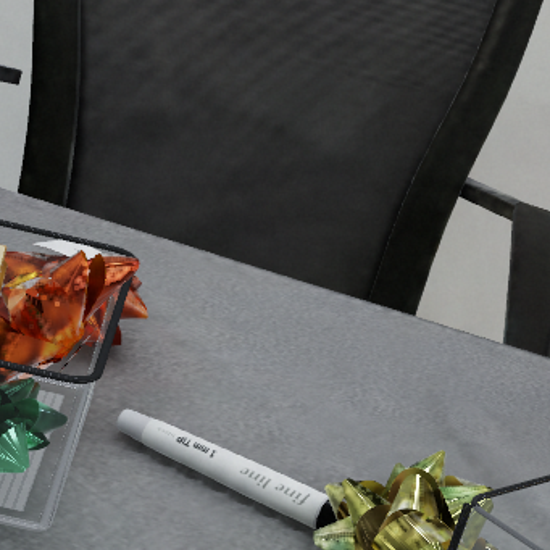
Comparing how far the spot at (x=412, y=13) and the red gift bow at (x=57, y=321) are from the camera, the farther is the spot at (x=412, y=13).
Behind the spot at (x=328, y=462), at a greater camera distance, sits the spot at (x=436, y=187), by eight hundred twenty-six millimetres.
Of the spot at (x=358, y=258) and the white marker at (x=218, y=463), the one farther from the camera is the spot at (x=358, y=258).
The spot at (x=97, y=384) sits six hundred twenty-five millimetres from the camera.
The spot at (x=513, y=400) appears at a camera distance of seven hundred thirteen millimetres.
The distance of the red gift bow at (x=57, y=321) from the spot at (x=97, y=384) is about eighty-one millimetres.
